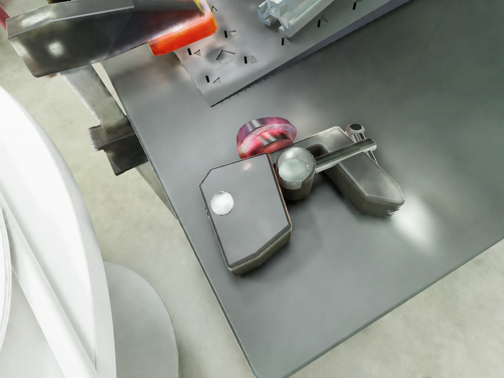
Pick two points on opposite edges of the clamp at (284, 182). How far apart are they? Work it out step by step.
Real size ≈ 8.1 cm
Edges: (206, 212), (376, 147)
Apparent size = √((376 - 206)² + (212 - 147)²) = 182 px
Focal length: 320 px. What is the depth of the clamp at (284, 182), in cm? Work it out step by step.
Distance from the camera = focal length · real size / apparent size = 320 · 8.1 / 182 = 14.2 cm
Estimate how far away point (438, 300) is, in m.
0.86
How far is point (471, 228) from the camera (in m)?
0.15
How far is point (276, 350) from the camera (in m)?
0.13
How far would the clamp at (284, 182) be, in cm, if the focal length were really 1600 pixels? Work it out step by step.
Distance from the camera = focal length · real size / apparent size = 1600 · 8.1 / 182 = 71.2 cm
